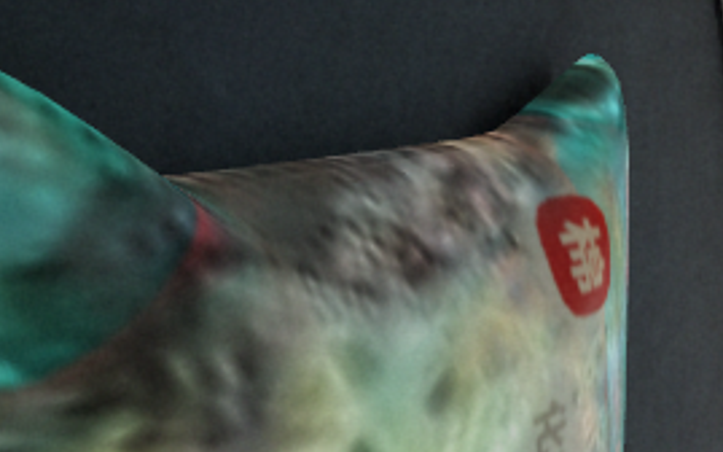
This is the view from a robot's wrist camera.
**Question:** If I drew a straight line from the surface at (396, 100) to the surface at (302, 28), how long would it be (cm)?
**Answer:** About 4 centimetres.

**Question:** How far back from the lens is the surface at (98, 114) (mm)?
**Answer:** Roughly 167 millimetres.

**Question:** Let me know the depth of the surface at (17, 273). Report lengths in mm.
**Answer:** 128 millimetres or so.

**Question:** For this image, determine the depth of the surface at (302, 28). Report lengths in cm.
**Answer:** Looks like 21 centimetres.

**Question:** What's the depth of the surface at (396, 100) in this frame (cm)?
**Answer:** Depth: 24 centimetres.

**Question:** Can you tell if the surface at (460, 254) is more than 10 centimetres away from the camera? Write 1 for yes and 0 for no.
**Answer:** 1

